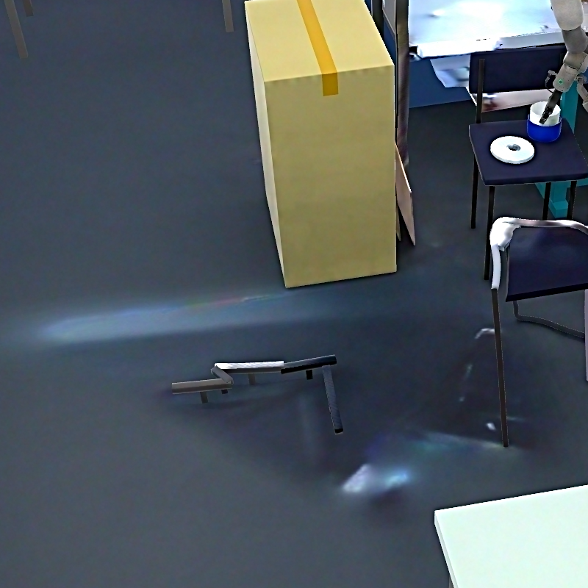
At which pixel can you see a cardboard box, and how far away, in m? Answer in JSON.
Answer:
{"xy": [322, 224], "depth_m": 3.519}

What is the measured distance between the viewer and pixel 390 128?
3.304 meters

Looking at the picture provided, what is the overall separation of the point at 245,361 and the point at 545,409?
1.012 meters

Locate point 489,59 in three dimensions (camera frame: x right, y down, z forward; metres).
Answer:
(0.677, -0.812, 3.406)

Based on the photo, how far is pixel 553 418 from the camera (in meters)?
3.110

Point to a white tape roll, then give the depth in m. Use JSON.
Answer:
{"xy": [501, 147], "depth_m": 3.405}

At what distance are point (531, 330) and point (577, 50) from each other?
0.952 m

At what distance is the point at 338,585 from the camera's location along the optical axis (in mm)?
2720

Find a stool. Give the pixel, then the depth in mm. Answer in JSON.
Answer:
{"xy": [564, 270], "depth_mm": 2855}

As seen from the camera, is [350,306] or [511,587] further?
[350,306]

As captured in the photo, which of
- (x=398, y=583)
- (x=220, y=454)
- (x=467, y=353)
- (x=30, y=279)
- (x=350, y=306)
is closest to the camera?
(x=398, y=583)

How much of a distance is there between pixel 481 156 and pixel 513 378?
0.771m

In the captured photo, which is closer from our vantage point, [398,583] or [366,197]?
[398,583]

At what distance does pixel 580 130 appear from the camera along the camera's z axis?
4.355 metres

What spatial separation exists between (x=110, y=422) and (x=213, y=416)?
0.336m

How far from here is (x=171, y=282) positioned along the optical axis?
376.4 cm

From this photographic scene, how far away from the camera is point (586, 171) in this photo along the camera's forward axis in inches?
129.66

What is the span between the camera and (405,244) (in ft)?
12.579

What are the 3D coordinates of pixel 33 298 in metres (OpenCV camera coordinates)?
(-0.980, 0.015, 3.755)

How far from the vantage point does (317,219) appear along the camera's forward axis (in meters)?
3.502

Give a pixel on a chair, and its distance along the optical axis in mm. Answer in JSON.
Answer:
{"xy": [499, 63], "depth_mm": 3416}
